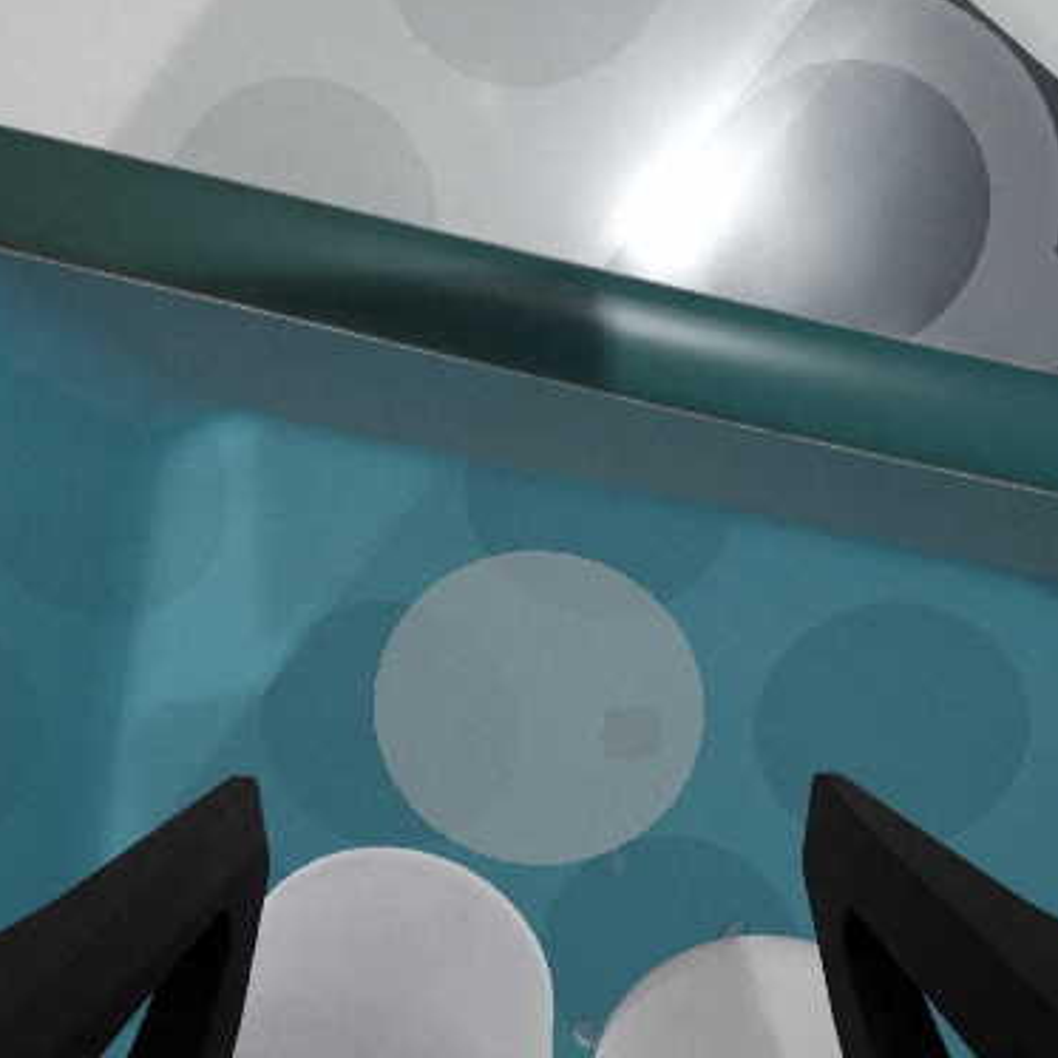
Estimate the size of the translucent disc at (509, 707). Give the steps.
True size: about 6.2 cm
Edge pixels: (375, 707), (703, 707)
Size in pixels = 703 - 375 = 328 px
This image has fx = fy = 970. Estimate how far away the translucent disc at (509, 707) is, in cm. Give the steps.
Distance from the camera = focal length * true size / size in pixels = 970 * 6.2 / 328 = 18.3 cm
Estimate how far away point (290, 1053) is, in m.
0.16
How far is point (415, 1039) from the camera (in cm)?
16.1
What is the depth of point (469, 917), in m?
0.18
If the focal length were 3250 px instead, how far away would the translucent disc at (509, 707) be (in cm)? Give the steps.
Distance from the camera = focal length * true size / size in pixels = 3250 * 6.2 / 328 = 61.4 cm
